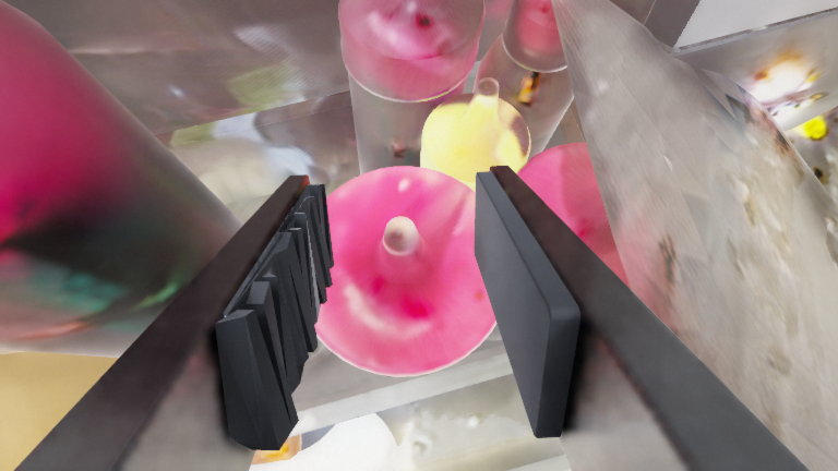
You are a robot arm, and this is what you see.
To point right at the spot at (792, 50), the image-frame shift for the gripper is up.
Of the spot at (799, 49) and the spot at (442, 296), the one with less distance to the fingertips is the spot at (442, 296).
The side of the gripper that the spot at (792, 50) is on is the right.
The approach-axis offset between the TCP and the spot at (792, 50) is 12.3 cm.
